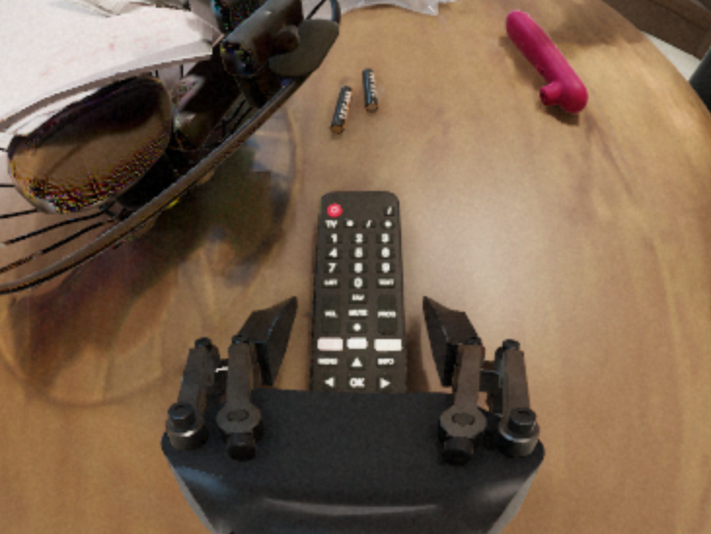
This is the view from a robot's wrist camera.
Point 373,252 lies ahead of the gripper tips, along the gripper axis, by 10 mm.
The gripper-frame vertical offset from the gripper line to point 223,133 comes out to 93 mm up.
To grasp point 133,199, the jaws have to slide left.
The forward distance from the fingertips along the tool axis to point 133,199 is 14 mm.
In this image, point 223,133 sits on the gripper's left.
The side-to-side move that centers the gripper on point 373,252 is 7 mm to the right.
